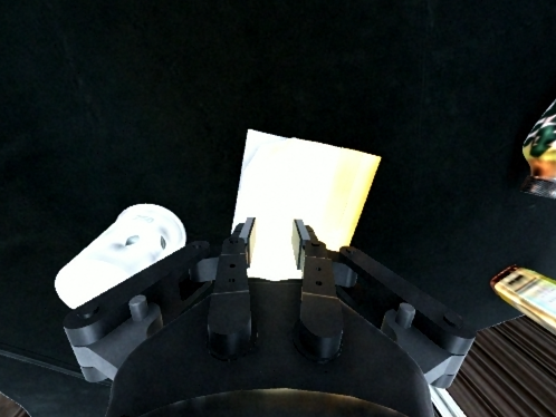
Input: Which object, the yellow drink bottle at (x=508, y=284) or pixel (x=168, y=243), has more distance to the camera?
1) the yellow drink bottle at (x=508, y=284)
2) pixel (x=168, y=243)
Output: 1
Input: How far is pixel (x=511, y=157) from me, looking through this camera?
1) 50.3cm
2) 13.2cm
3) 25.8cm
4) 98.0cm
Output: 3
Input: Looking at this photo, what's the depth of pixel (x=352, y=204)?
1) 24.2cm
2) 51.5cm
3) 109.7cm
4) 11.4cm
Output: 1
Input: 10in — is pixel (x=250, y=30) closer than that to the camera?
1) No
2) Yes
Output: 2
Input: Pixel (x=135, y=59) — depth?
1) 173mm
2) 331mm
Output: 1
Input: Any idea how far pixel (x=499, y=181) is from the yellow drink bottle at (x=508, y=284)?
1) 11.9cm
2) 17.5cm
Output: 2
